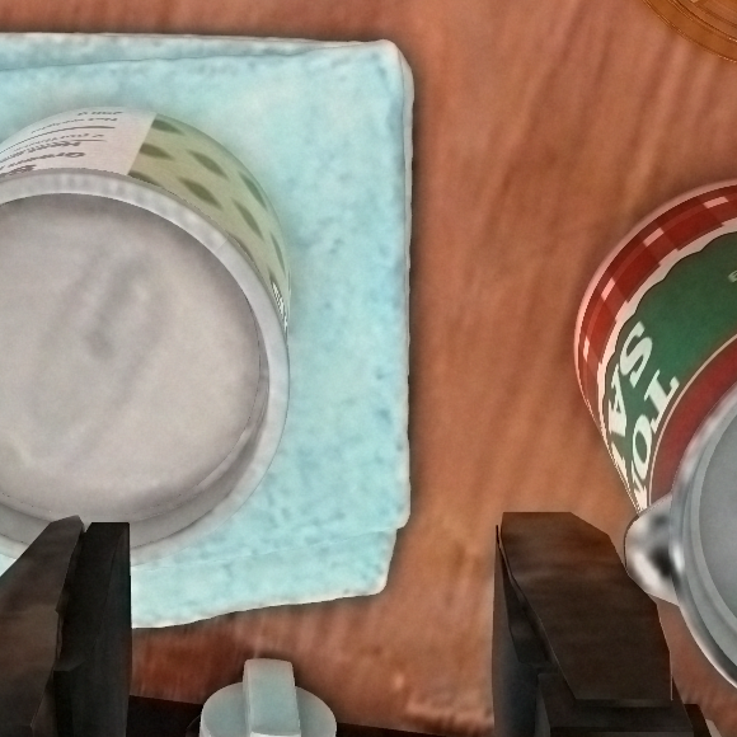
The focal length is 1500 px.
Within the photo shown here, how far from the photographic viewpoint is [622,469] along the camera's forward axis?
0.872 feet

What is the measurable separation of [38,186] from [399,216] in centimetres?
8.2

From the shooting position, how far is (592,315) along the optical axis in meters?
0.291

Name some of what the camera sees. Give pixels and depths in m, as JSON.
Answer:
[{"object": "tomato sauce can", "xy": [708, 272], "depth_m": 0.256}]

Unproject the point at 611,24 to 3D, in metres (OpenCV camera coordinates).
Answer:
(0.046, -0.065, 0.283)

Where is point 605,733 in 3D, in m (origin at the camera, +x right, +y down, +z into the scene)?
(0.024, 0.037, 0.154)

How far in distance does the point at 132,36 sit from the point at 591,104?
0.088 meters

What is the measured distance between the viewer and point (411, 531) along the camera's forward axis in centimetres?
32.1

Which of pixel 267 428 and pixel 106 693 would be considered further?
pixel 267 428

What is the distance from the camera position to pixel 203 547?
31.1 cm

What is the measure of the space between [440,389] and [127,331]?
0.084 m

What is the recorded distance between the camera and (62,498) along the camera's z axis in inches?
10.09

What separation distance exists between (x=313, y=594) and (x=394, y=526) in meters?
0.024

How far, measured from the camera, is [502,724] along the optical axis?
0.181 meters

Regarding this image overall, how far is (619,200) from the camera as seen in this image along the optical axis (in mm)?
296

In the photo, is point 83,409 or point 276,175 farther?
point 276,175

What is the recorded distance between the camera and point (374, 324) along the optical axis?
0.965ft

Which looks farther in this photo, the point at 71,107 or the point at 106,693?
the point at 71,107
